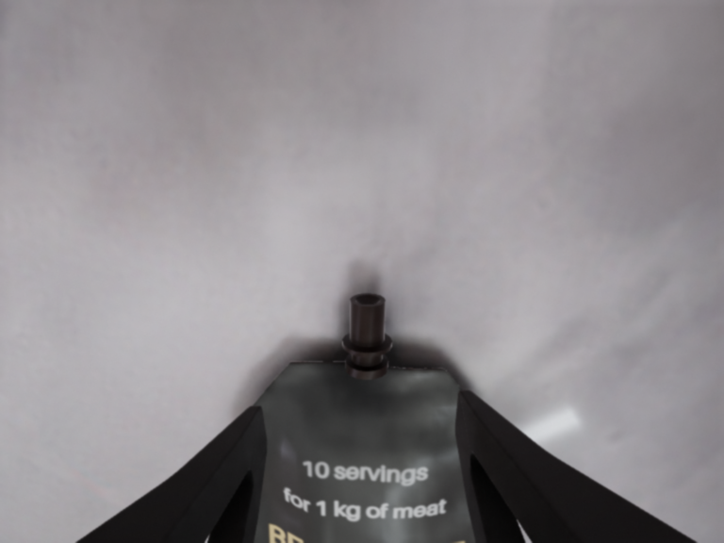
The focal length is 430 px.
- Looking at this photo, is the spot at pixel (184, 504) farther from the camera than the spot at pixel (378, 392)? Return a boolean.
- False
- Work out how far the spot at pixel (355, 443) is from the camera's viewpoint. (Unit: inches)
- 5.7 inches
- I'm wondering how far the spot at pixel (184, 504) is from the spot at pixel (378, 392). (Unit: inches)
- 3.2 inches
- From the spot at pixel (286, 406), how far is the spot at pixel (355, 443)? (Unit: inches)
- 1.0 inches
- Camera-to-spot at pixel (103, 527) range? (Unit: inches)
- 2.4 inches
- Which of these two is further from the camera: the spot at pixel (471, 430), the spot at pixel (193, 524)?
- The spot at pixel (471, 430)
